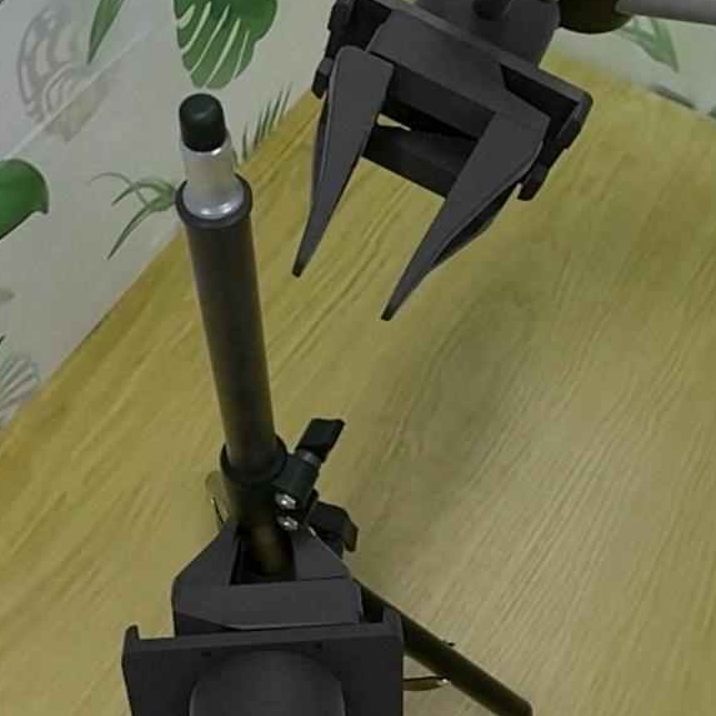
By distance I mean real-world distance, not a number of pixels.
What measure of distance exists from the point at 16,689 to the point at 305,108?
50.4 centimetres

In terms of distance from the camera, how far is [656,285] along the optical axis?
0.830 meters

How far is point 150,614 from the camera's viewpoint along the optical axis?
27.33 inches

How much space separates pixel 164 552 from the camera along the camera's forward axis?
715 mm

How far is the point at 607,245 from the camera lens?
84.8 centimetres

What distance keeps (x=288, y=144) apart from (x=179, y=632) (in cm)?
55.2

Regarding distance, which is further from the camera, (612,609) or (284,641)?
(612,609)

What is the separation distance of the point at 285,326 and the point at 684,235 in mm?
316

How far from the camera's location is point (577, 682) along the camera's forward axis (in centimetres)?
67.8

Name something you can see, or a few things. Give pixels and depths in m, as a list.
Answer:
- black tripod stand (219, 244): 0.297 m

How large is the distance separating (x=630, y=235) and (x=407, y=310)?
187 millimetres

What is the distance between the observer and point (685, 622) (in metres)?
0.699

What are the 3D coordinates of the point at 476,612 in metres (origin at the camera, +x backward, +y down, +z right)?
(-0.699, 0.159, 0.074)

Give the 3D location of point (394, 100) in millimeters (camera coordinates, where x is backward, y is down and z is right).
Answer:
(-447, -105, 15)

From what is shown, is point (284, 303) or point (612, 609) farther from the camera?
point (284, 303)

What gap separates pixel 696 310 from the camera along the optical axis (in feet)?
2.688

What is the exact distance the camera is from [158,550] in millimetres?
716

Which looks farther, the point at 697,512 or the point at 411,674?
the point at 697,512
